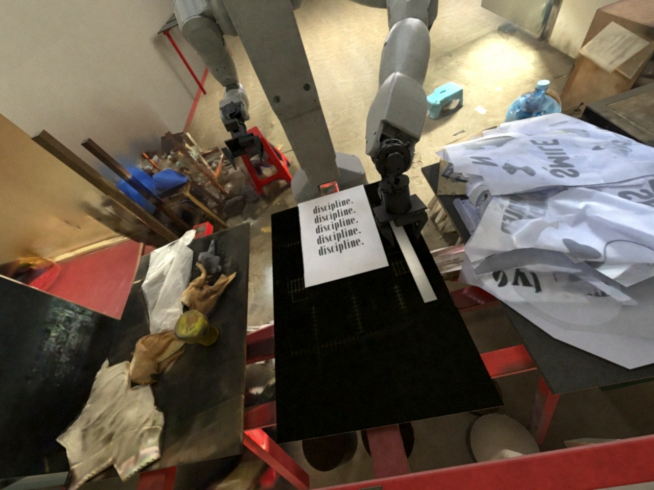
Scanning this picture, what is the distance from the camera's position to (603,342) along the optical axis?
43.6 centimetres

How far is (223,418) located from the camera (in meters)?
0.538

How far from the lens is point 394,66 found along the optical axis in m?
0.531

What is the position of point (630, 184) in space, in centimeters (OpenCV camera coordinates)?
(61.9, -12.4, 53.6)

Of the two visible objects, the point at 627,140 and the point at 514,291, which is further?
the point at 627,140

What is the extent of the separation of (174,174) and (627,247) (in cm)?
225.9

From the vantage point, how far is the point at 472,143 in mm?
710

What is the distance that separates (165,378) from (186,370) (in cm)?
5.6

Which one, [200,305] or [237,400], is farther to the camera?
[200,305]

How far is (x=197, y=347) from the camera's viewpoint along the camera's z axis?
0.649 meters

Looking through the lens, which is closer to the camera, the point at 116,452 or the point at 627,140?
the point at 116,452

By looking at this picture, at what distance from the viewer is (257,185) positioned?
2287 millimetres

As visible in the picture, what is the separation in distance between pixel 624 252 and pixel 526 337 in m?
0.223

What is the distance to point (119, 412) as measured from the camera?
0.576 metres

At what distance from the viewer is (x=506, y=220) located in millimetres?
540

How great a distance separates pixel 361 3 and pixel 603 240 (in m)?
0.835

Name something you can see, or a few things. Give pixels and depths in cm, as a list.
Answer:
- silver metal ruler [415, 265]: 60.8 cm
- cream rag [90, 443]: 56.2 cm
- printed white sheet [499, 154]: 63.7 cm
- white paper sheet [333, 250]: 69.6 cm
- dark board [549, 357]: 45.0 cm
- red stool [280, 174]: 230.6 cm

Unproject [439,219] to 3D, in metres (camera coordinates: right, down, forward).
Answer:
(0.700, -0.157, 1.636)
